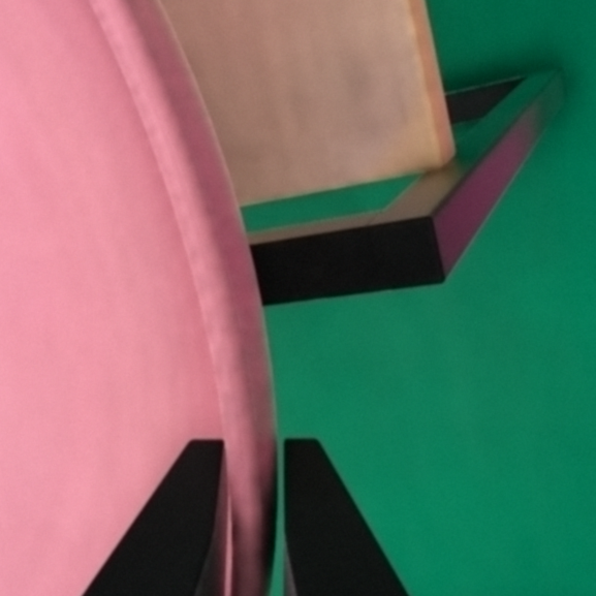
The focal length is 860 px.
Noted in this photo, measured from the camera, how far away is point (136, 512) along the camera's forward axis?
11.5 centimetres

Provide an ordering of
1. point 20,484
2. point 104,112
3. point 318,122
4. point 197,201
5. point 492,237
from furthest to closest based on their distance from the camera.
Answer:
point 492,237 → point 318,122 → point 20,484 → point 104,112 → point 197,201

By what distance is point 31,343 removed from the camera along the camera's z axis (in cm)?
11.6

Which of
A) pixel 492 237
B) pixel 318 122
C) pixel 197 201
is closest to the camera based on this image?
pixel 197 201

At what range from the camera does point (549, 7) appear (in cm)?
26.6

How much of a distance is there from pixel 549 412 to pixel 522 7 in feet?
0.46

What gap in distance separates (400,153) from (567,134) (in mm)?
150

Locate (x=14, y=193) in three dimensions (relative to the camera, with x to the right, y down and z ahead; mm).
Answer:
(-36, -13, 109)

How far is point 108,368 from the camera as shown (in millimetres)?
111

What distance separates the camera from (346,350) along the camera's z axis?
334 millimetres

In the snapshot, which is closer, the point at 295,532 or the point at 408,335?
the point at 295,532

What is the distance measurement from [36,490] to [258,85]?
0.253ft

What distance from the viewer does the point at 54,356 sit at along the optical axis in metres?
0.12

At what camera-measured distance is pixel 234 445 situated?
0.07 m

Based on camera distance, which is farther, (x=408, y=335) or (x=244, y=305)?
(x=408, y=335)

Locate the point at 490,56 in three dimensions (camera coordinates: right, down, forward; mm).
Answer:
(62, -78, 277)

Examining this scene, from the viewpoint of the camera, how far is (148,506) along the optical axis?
2.94 inches

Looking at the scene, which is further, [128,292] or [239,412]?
[128,292]

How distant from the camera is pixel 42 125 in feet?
0.34

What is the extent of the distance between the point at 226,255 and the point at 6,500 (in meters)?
0.07

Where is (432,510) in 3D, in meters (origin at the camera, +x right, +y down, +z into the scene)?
(0.054, 0.085, 0.345)

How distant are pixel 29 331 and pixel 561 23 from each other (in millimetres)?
211

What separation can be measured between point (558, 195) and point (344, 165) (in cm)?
15.5
